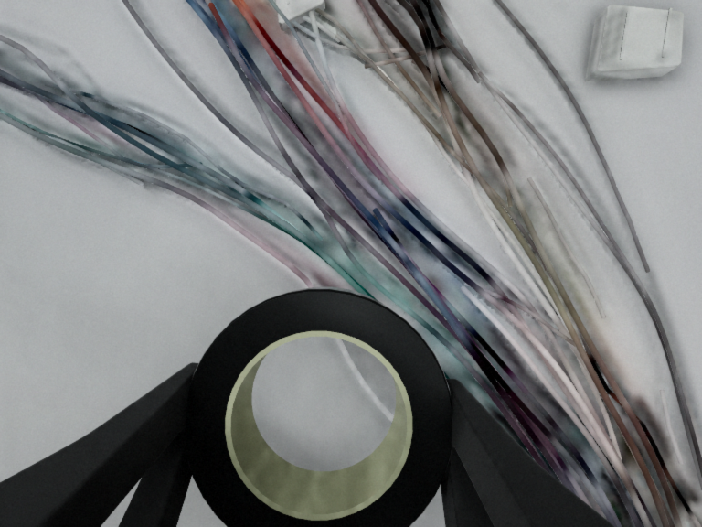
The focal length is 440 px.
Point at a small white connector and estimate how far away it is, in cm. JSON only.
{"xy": [634, 48], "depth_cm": 14.3}
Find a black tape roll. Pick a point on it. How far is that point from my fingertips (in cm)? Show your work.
Where the fingertips would meet: at (323, 390), depth: about 10.6 cm
Black tape roll: at (398, 478), depth: about 9.3 cm
Forward = object depth - fingertip depth = 9.3 - 10.6 = -1.3 cm
Right of the fingertips: about 1.6 cm
Down from the fingertips: about 1.5 cm
Distance = sqrt(forward^2 + right^2 + down^2) = sqrt((-1.3)^2 + 1.6^2 + 1.5^2) = 2.5 cm
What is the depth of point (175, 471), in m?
0.091
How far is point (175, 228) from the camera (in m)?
0.152
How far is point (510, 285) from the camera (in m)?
0.147
